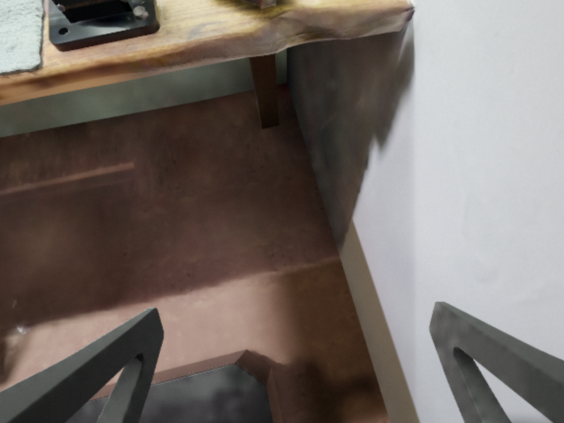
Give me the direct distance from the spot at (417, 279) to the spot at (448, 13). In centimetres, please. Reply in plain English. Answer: From the spot at (417, 279) to the spot at (448, 13) it is 35.0 cm.
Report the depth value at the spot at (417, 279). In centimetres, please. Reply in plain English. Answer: The spot at (417, 279) is at a depth of 45.0 cm.
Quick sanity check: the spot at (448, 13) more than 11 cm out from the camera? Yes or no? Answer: Yes.
